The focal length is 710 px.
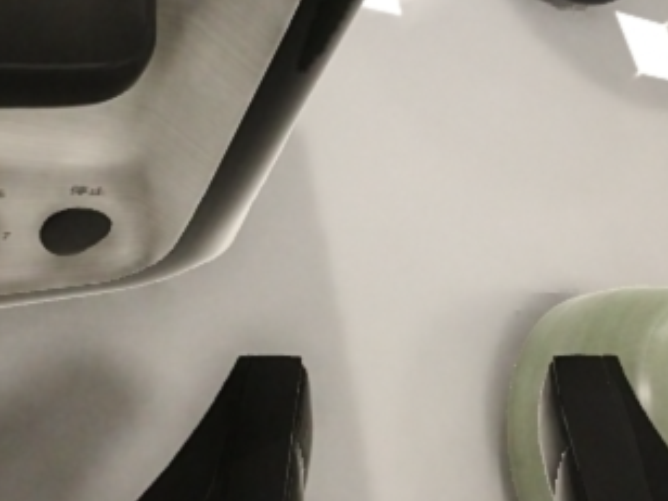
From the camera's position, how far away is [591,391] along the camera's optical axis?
0.13 m

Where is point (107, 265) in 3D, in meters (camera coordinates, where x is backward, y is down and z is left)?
(-0.167, 0.004, 0.051)

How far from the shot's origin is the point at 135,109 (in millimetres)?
131

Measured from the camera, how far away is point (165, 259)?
0.17 metres

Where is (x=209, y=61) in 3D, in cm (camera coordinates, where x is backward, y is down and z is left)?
(-11.8, -3.1, 2.0)

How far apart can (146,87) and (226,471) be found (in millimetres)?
67

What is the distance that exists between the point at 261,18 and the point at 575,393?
0.08 meters

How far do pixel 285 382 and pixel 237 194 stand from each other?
0.04 metres

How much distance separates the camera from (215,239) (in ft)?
0.58

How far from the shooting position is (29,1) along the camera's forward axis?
81 millimetres

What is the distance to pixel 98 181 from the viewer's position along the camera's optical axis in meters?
0.15

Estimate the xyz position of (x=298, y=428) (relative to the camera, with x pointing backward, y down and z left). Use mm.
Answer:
(-125, 31, 6)

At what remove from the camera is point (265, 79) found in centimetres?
12.0

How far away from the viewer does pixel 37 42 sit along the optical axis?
81 millimetres

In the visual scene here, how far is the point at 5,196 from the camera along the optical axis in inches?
5.52
